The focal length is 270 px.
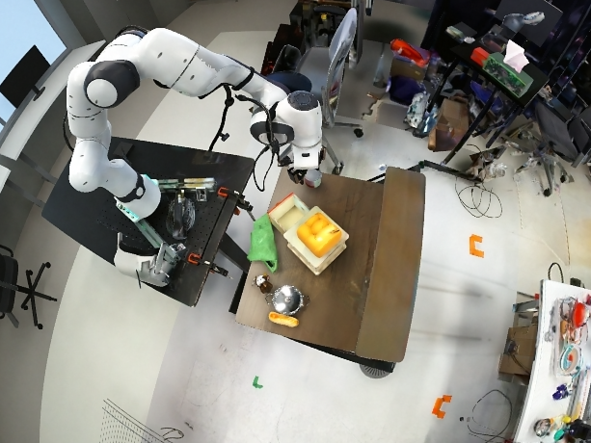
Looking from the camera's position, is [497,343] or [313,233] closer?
[313,233]

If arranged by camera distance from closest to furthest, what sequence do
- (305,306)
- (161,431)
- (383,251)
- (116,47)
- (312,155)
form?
(116,47) < (312,155) < (383,251) < (305,306) < (161,431)

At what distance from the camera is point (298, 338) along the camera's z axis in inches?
32.30

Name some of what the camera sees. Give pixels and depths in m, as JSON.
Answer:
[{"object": "wooden box", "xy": [298, 213], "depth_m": 0.975}, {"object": "silver pot lid", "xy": [288, 297], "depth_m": 0.846}, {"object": "green cloth", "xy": [261, 231], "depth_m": 0.960}]

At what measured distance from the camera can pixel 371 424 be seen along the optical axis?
1216mm

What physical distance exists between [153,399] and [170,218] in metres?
1.38

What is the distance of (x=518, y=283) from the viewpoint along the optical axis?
1.40 m

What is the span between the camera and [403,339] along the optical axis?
0.67 meters

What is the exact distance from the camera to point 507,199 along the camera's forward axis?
1.63m

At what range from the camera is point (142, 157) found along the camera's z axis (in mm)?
1105

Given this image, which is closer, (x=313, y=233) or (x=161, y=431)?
(x=313, y=233)

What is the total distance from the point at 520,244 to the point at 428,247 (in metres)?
0.80

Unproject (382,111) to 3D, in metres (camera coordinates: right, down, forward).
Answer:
(0.722, -0.923, 2.042)

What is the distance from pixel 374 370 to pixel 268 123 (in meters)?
1.42

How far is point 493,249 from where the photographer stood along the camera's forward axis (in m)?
1.51

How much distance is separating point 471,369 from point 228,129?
8.282 ft

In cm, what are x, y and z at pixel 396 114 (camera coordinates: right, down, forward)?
(84.2, -89.8, 201.9)

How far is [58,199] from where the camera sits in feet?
3.58
